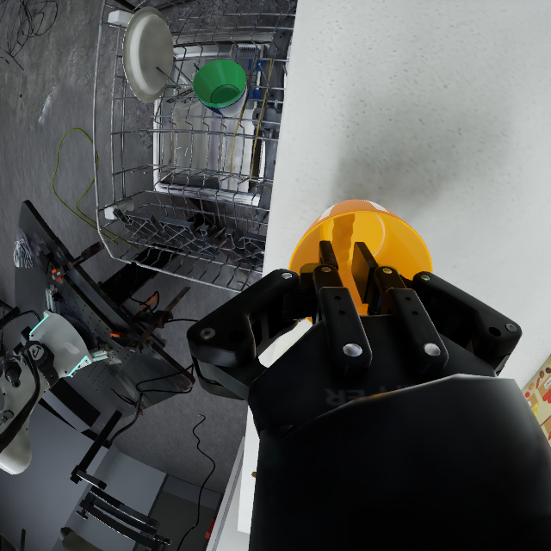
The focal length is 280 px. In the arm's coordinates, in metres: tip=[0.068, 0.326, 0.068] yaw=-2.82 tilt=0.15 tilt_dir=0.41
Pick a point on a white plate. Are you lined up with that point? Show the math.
White plate: at (149, 25)
Spot straight below the gripper: (340, 252)
Offset right in the picture ≈ -0.277 m
Offset up in the picture ≈ 0.272 m
Picture right, in the arm's axes = (cos(yaw), sin(yaw)) = (cos(-2.82), sin(-2.82)) = (-0.949, -0.316)
Picture up, in the arm's axes = (-sin(yaw), cos(yaw)) = (0.316, -0.949)
Move = offset right * picture right + offset up * picture up = -0.277 * (-0.949, -0.316) + 0.272 * (0.316, -0.949) = (0.349, -0.171) m
New position = tip + move = (0.068, 0.326) + (0.349, -0.171) = (0.417, 0.155) m
Distance to move = sqrt(0.349^2 + (-0.171)^2) = 0.389 m
Lined up (within 0.02 m)? 0.389 >= 0.02, so no
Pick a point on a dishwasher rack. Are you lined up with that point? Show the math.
Dishwasher rack: at (269, 108)
Spot straight below the gripper: (340, 252)
Offset right in the picture ≈ -0.118 m
Offset up in the picture ≈ 0.113 m
Picture right, in the arm's axes = (cos(yaw), sin(yaw)) = (cos(-2.82), sin(-2.82)) = (-0.949, -0.316)
Picture up, in the arm's axes = (-sin(yaw), cos(yaw)) = (0.316, -0.949)
Move = offset right * picture right + offset up * picture up = -0.118 * (-0.949, -0.316) + 0.113 * (0.316, -0.949) = (0.148, -0.070) m
New position = tip + move = (0.068, 0.326) + (0.148, -0.070) = (0.216, 0.256) m
Distance to move = sqrt(0.148^2 + (-0.070)^2) = 0.164 m
Lined up (within 0.02 m)? 0.164 >= 0.02, so no
